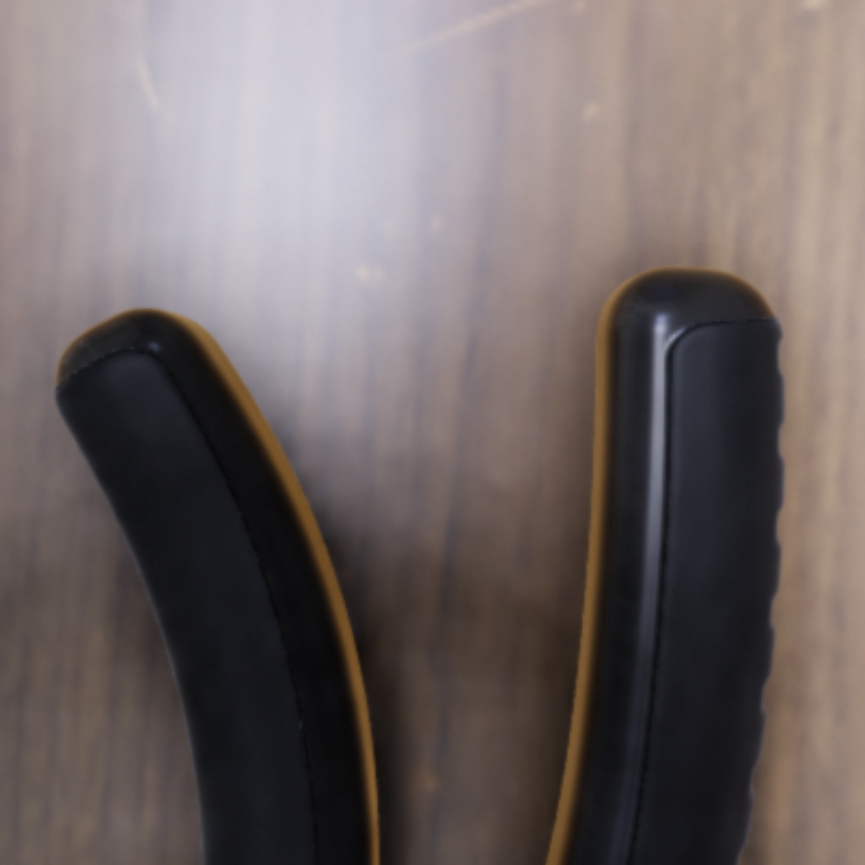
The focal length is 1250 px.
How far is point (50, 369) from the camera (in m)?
0.158
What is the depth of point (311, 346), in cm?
15.7
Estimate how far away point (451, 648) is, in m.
0.159
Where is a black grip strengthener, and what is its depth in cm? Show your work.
Pixel: (667, 773)
Edges: (582, 627), (771, 657)
Span in pixels = √((771 − 582)² + (657 − 627)²) = 191 px
Physical span ≈ 2.2 cm
Depth = focal length × physical span ÷ span in pixels = 1250 × 2.2 ÷ 191 = 14.4 cm
